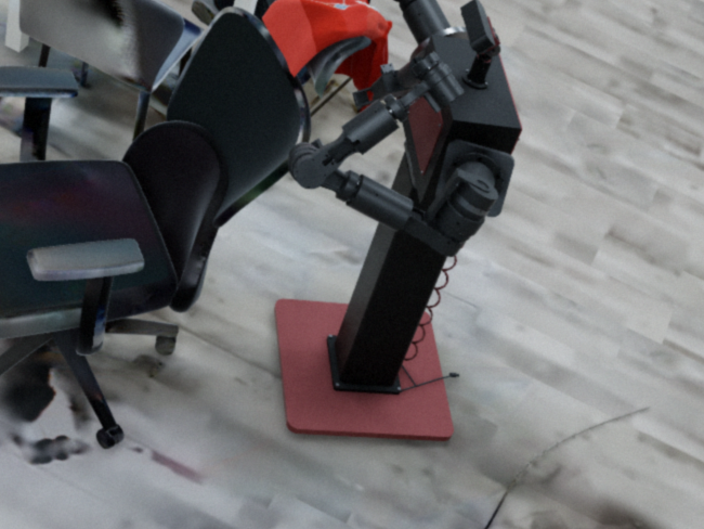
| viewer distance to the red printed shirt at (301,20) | 3.1 meters |
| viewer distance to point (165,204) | 3.5 meters |
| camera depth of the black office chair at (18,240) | 3.3 meters |
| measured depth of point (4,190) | 3.4 meters |
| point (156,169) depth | 3.6 meters |
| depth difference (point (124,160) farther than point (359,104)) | 0.6 meters |
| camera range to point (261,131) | 3.3 meters |
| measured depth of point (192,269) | 3.3 meters |
